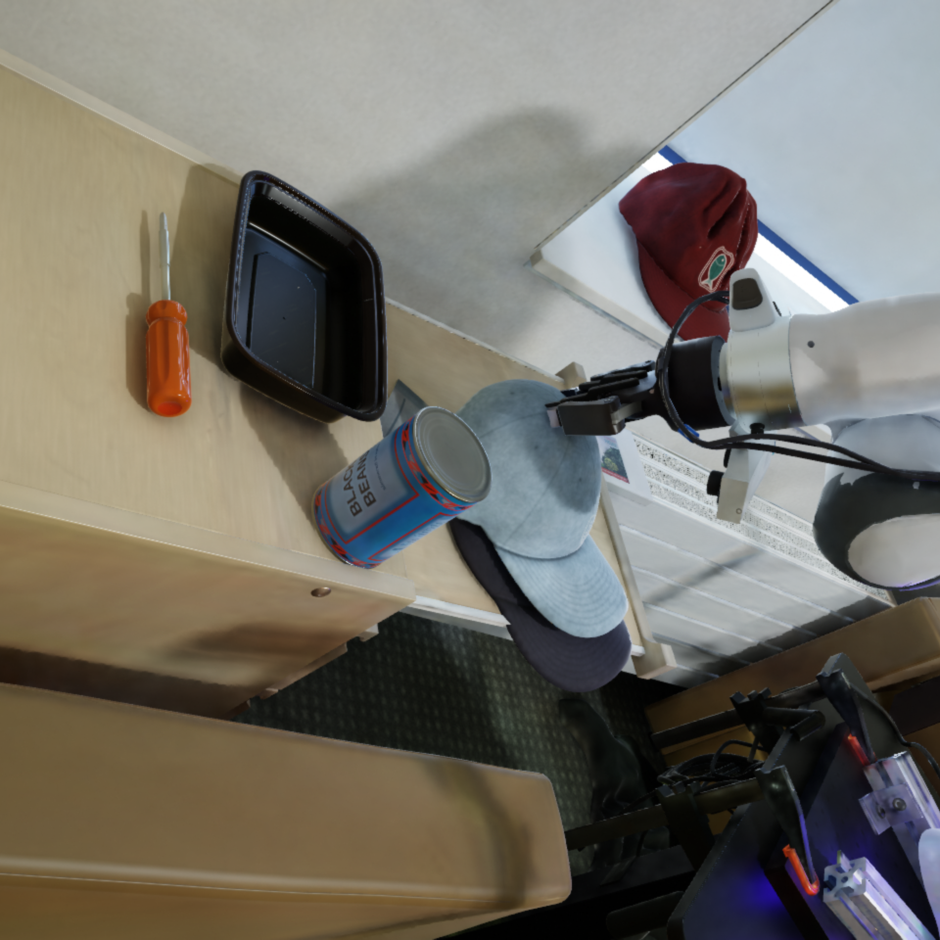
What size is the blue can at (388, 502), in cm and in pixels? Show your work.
Actual size ≈ 13.5 cm
Opposite edges: (327, 549), (476, 436)
Apparent size = √((476 − 327)² + (549 − 436)²) = 187 px
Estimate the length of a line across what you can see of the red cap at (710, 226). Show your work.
Actual size ≈ 17.9 cm
Opposite edges: (638, 262), (756, 205)
Apparent size = √((756 − 638)² + (262 − 205)²) = 131 px
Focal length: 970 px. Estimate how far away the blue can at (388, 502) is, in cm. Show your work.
Depth = focal length × actual size / apparent size = 970 × 13.5 / 187 = 70.0 cm
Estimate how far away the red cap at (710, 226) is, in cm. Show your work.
Depth = focal length × actual size / apparent size = 970 × 17.9 / 131 = 132.5 cm
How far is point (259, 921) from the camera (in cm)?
66.6
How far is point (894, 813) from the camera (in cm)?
100.8
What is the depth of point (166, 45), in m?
0.859
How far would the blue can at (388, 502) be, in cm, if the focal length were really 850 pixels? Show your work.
Depth = focal length × actual size / apparent size = 850 × 13.5 / 187 = 61.4 cm
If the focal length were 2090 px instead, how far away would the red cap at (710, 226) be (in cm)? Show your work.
Depth = focal length × actual size / apparent size = 2090 × 17.9 / 131 = 285.6 cm
